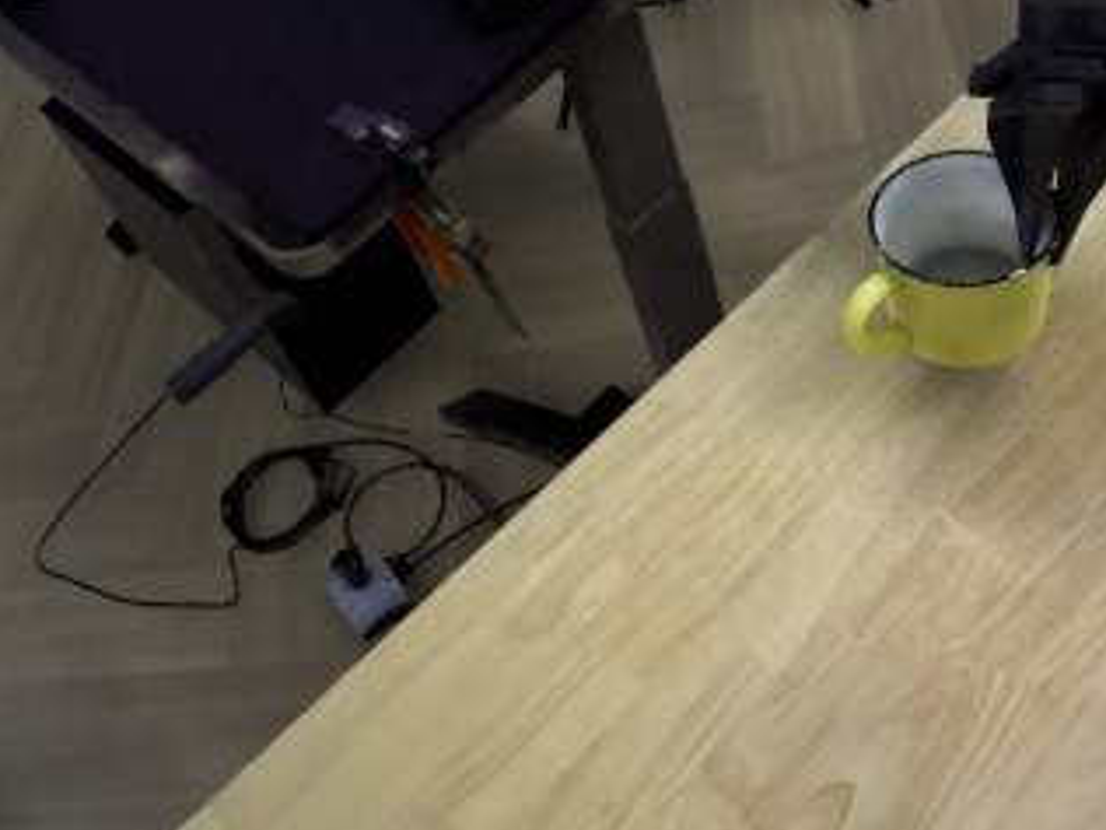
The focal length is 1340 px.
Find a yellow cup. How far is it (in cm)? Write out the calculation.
Position in the image: (950, 208)
Edge pixels: (935, 360), (974, 151)
Apparent span = sqrt((974 - 935)**2 + (360 - 151)**2) = 213 px
Physical span ~ 11.7 cm
Depth = focal length * physical span / apparent span = 1340 * 11.7 / 213 = 73.6 cm
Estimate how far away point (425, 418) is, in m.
1.79
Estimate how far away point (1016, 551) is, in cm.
71.6
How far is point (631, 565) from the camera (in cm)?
77.7
